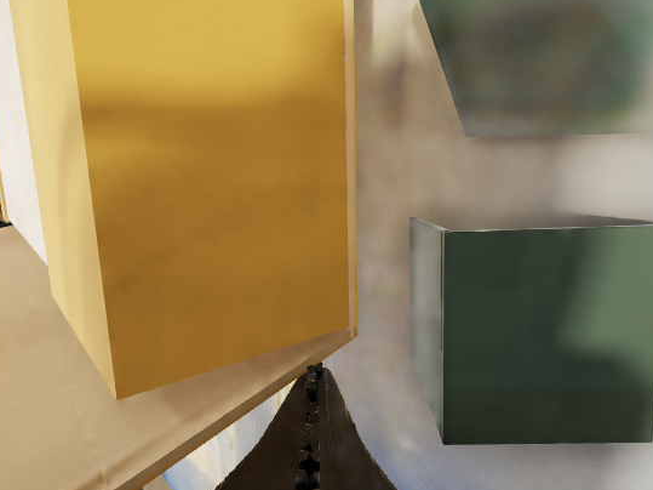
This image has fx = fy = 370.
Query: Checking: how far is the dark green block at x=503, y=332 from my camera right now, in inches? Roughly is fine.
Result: I'd say 3 inches.
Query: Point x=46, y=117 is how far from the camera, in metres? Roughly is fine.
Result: 0.08 metres, roughly.
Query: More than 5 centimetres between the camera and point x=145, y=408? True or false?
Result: true
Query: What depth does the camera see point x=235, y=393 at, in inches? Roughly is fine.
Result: 3 inches from the camera.
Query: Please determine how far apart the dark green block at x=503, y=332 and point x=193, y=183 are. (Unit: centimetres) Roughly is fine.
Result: Roughly 7 centimetres.
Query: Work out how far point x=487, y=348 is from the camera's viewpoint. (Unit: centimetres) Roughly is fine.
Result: Approximately 7 centimetres.
